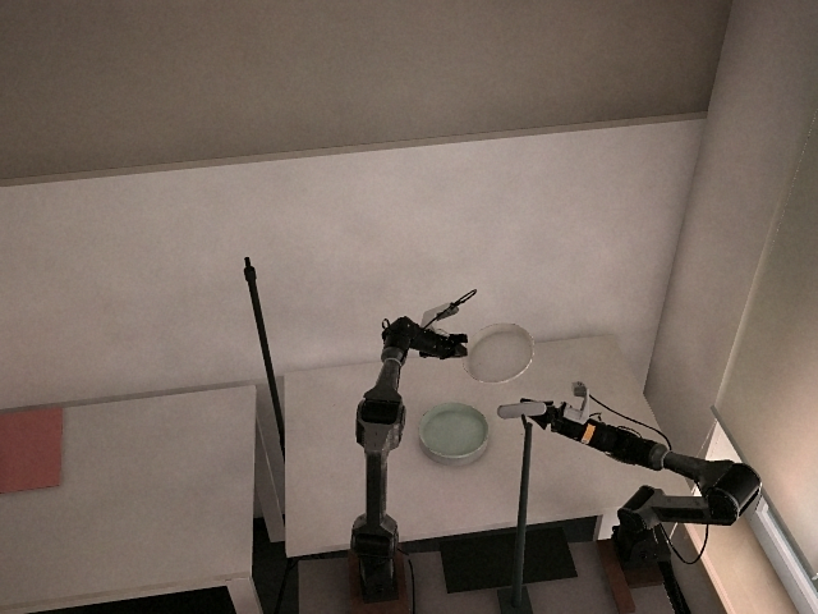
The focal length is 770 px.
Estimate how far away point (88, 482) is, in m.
1.982
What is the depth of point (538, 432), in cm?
205.8
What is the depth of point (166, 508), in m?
1.914
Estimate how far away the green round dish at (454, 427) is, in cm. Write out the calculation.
Actual size: about 18.2 cm
Opposite edges: (419, 430), (487, 430)
Apparent size = 487 - 419 = 68 px
Distance from the camera = focal length * actual size / apparent size = 770 * 18.2 / 68 = 206.1 cm
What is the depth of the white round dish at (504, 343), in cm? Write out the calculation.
Actual size: about 17.1 cm
Opposite edges: (467, 353), (533, 353)
Apparent size = 533 - 467 = 66 px
Distance from the camera = focal length * actual size / apparent size = 770 * 17.1 / 66 = 199.5 cm
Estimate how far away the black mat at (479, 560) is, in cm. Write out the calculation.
Actual size: about 13.0 cm
Opposite edges: (477, 537), (483, 589)
Apparent size = sqrt((483 - 477)^2 + (589 - 537)^2) = 52 px
Distance from the camera = focal length * actual size / apparent size = 770 * 13.0 / 52 = 192.5 cm
